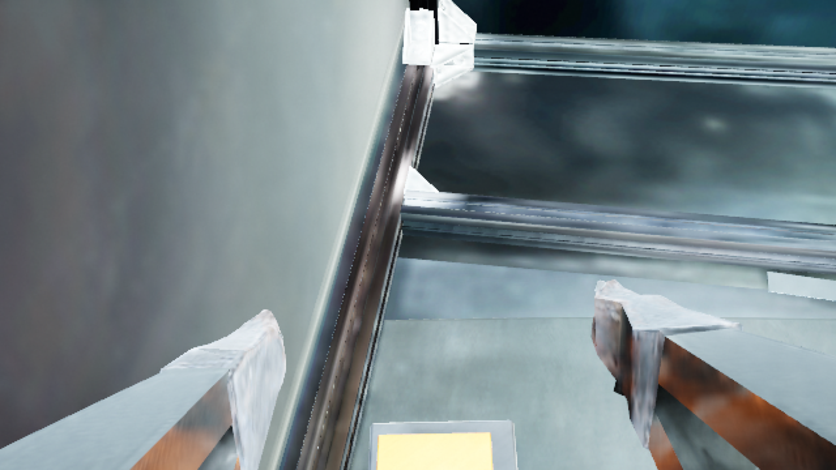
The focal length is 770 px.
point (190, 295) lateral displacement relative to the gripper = 0.07 meters to the left.
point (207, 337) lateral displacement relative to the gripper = 0.07 meters to the left.
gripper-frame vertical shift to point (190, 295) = 0.04 meters down.
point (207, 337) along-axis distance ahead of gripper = 0.07 meters.
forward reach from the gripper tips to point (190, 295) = 0.07 meters.
